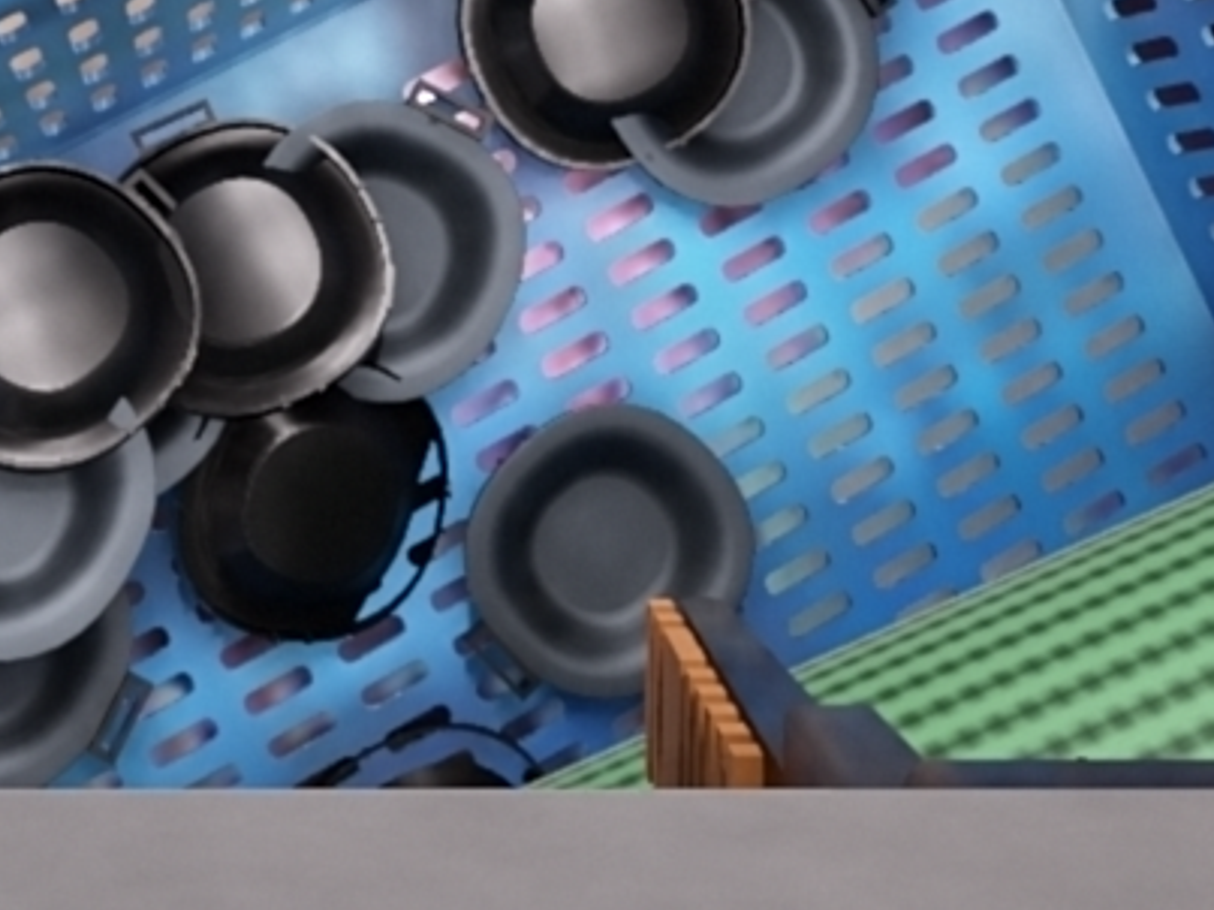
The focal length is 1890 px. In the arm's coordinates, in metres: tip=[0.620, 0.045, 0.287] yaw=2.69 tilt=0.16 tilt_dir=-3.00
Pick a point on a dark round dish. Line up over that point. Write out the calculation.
Dark round dish: at (37, 257)
Where the gripper would land: (154, 409)
Gap right in the image ≈ -0.023 m
Gap up in the image ≈ 0.032 m
Image right, in the arm's axes = (cos(yaw), sin(yaw)) = (cos(2.69), sin(2.69)) = (-0.900, 0.436)
Image up, in the arm's axes = (-sin(yaw), cos(yaw)) = (-0.436, -0.900)
Move = gap right · image right + gap up · image up = -0.023 · (-0.900, 0.436) + 0.032 · (-0.436, -0.900) = (0.007, -0.039) m
Goal = tip + move = (0.620, 0.045) + (0.007, -0.039) = (0.627, 0.006) m
Length of the move = √(0.007² + (-0.039)²) = 0.040 m
Lined up before the move (within 0.02 m)? 0.040 ≥ 0.02, so no
